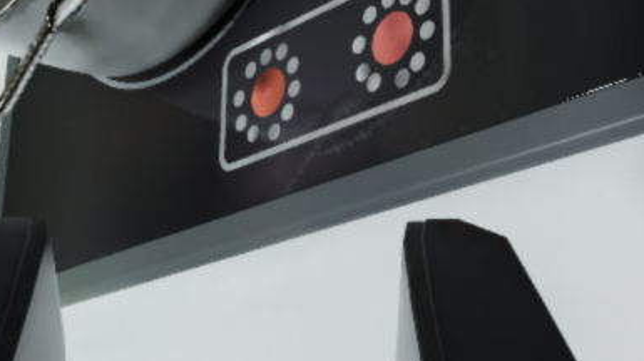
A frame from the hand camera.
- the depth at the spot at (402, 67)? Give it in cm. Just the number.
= 24.0
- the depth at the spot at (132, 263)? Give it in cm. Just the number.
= 29.3
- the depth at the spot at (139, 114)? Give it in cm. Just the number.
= 30.6
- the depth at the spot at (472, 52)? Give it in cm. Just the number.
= 22.7
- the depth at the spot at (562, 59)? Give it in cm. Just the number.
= 21.1
